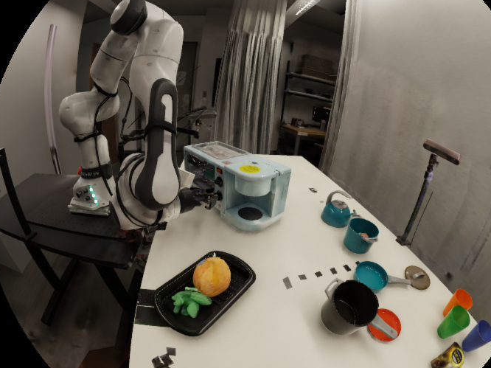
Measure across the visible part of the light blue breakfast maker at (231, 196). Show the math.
True span: about 23.6 cm
Endpoints: (227, 221), (238, 156)
Apparent span = sqrt((238 - 227)^2 + (221 - 156)^2) = 66 px
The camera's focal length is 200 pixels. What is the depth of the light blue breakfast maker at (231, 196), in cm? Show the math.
Distance = focal length * true span / apparent span = 200 * 23.6 / 66 = 71.5 cm
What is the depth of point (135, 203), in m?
0.367
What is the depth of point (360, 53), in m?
1.123
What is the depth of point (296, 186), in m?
1.019
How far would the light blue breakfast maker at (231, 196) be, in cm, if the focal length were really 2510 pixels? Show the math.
Distance = focal length * true span / apparent span = 2510 * 23.6 / 66 = 897.5 cm
